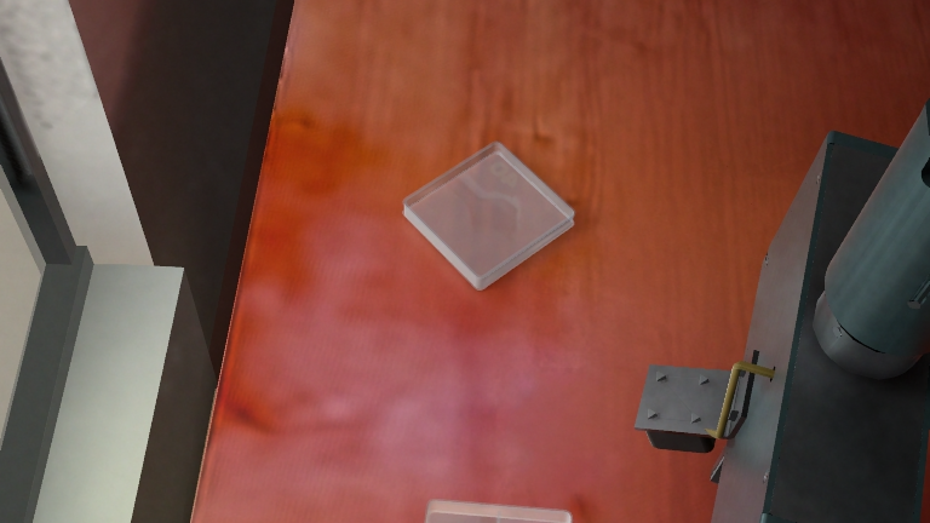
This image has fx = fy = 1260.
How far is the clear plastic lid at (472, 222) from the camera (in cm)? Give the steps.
True span ≈ 7.1 cm
Opposite edges: (436, 249), (538, 176)
Span in pixels = √((538 − 436)² + (249 − 176)²) = 125 px
Distance from the camera = focal length × true span / span in pixels = 1260 × 7.1 / 125 = 71.6 cm
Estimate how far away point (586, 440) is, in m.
0.608
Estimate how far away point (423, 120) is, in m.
0.720
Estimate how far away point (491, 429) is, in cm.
61.0
